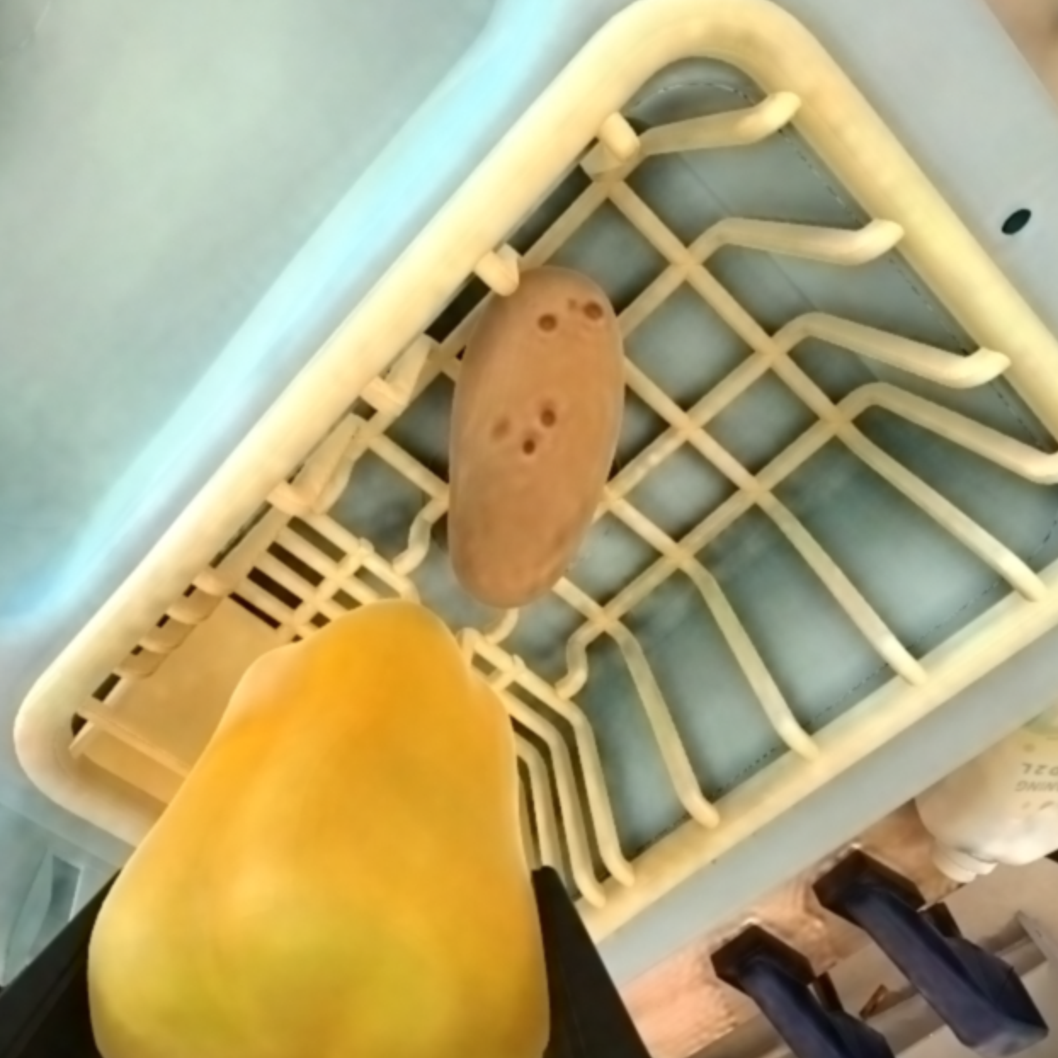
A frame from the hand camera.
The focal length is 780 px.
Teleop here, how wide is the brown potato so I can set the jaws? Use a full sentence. To fit around the brown potato, the fingers should spread 3.3 cm.
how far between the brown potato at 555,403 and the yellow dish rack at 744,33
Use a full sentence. The Euclidean distance from the brown potato at 555,403 to the yellow dish rack at 744,33 measures 6.5 cm.
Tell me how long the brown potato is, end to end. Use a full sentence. A ruler laid along the brown potato would read about 7.3 cm.
